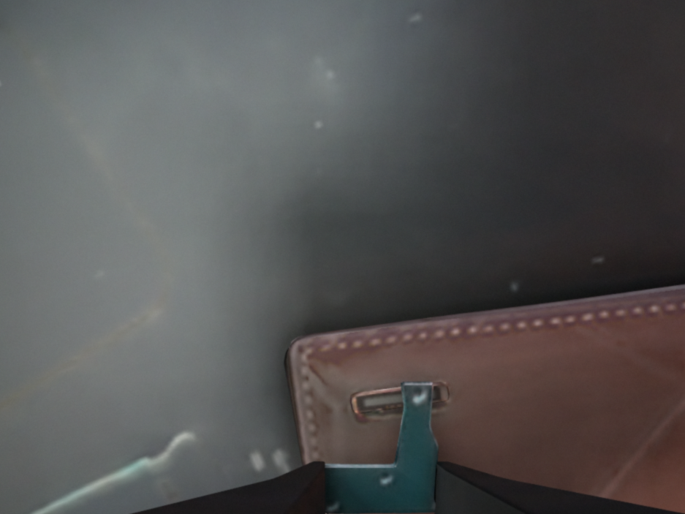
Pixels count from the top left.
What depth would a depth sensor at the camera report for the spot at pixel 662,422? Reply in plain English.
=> 18.3 cm.
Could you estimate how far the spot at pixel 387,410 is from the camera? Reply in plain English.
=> That's 18.3 cm.
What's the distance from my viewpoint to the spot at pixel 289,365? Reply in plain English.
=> Maybe 18.6 cm.
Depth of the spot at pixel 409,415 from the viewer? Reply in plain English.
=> The spot at pixel 409,415 sits about 15.9 cm away.
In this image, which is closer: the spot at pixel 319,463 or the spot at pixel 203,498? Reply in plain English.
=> The spot at pixel 203,498 is closer to the camera.
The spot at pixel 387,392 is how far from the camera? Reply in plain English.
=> The depth is 18.1 cm.
